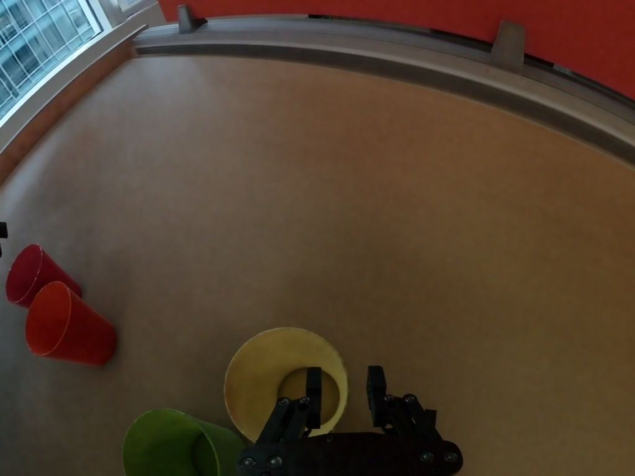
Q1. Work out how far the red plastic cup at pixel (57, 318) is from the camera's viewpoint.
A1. It's roughly 25.7cm from the lens.

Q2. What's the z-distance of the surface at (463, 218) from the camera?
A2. Maybe 30.5cm.

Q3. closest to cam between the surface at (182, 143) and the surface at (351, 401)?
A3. It looks like the surface at (351, 401) is nearer.

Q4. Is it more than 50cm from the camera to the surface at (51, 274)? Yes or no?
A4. no

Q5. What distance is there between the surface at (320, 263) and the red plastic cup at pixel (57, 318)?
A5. 28.6cm or so.

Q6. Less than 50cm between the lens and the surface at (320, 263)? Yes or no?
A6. yes

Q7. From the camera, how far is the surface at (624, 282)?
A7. It's about 23.2cm away.

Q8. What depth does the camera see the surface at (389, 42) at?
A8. 42.8cm from the camera.

